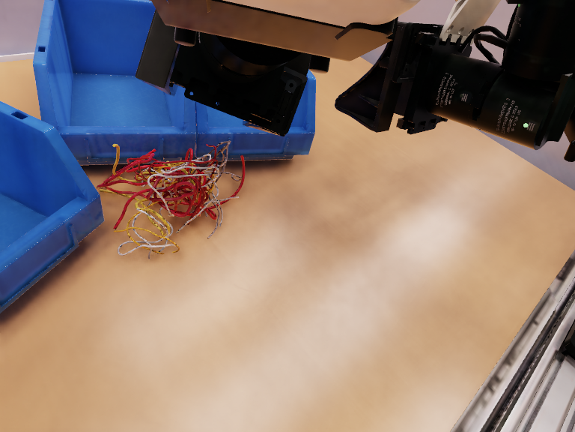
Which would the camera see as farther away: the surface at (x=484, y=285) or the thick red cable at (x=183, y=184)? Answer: the surface at (x=484, y=285)
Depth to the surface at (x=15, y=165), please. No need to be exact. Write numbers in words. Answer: thirty-five centimetres
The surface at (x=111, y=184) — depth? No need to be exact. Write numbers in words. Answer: thirty-nine centimetres
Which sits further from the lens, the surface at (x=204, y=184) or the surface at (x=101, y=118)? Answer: the surface at (x=101, y=118)
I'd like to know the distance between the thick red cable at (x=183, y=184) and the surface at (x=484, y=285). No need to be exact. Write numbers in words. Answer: thirty-seven centimetres
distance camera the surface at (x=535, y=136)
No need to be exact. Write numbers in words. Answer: thirty-one centimetres
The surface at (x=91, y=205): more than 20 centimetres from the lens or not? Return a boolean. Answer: true
